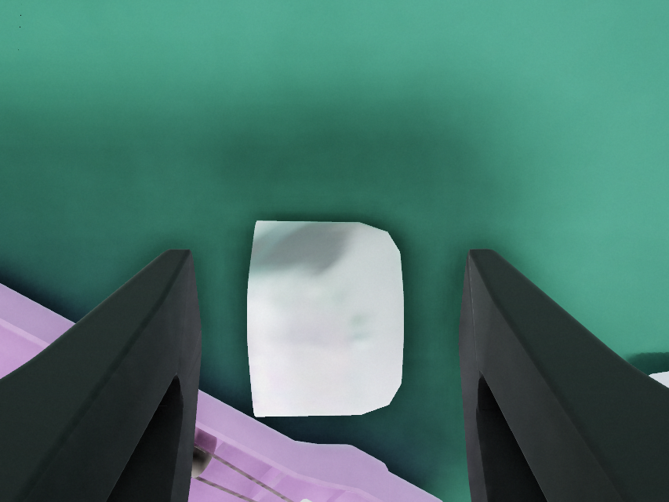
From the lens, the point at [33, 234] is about 11.4 cm away.
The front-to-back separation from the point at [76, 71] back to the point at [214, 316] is 2.1 cm.
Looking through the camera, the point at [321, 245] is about 10.3 cm away.
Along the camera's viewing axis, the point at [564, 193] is 10.9 cm out.
